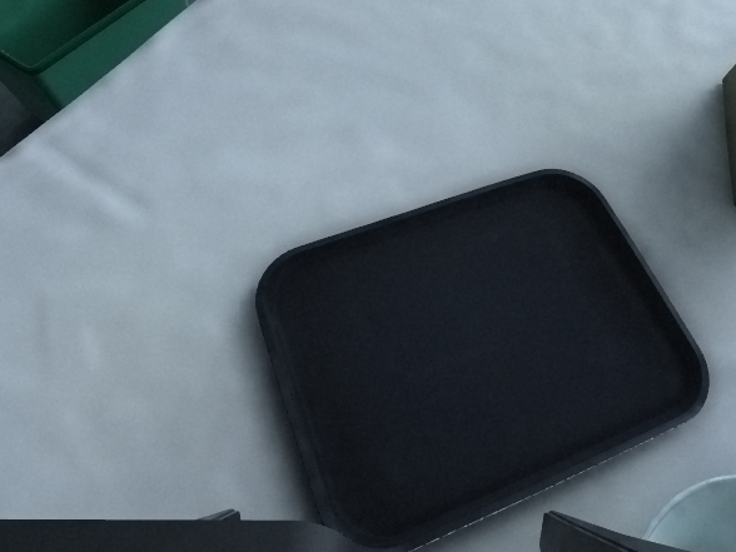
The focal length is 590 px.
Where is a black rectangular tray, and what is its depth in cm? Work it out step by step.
Pixel: (387, 372)
Edges: (291, 427), (648, 265)
Span in the image = √((648 − 291)² + (427 − 265)²) = 392 px
Actual span ≈ 20.7 cm
Distance from the camera = focal length × actual span / span in the image = 590 × 20.7 / 392 = 31.2 cm
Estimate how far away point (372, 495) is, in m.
0.271
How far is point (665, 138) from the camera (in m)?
0.392
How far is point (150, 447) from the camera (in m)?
0.274
